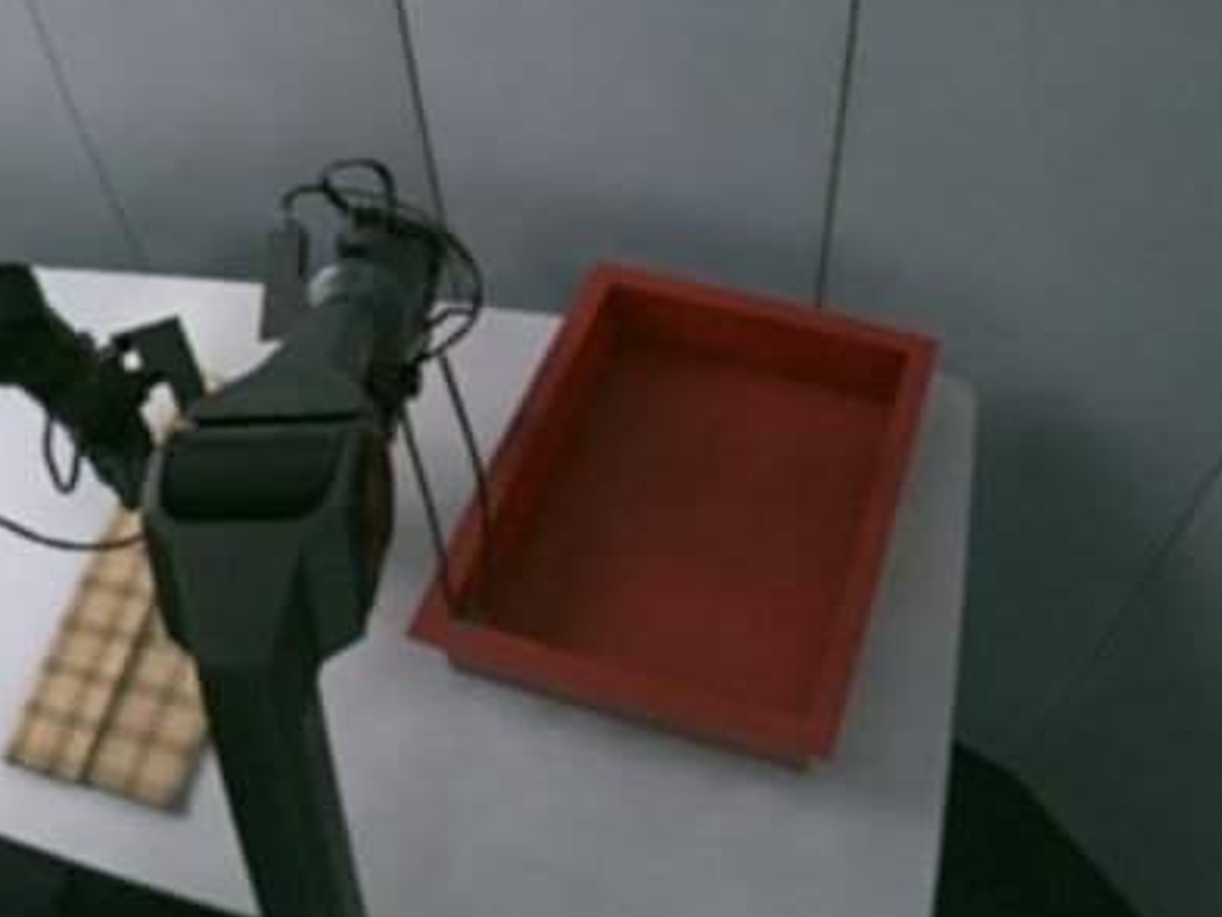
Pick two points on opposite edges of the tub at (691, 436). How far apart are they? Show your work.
True span ≈ 29.9 cm
Edges: (491, 454), (882, 559)
Apparent span = √((882 - 491)² + (559 - 454)²) = 405 px
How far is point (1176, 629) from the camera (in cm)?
109.7
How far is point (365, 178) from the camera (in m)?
1.075
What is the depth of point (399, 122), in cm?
101.0
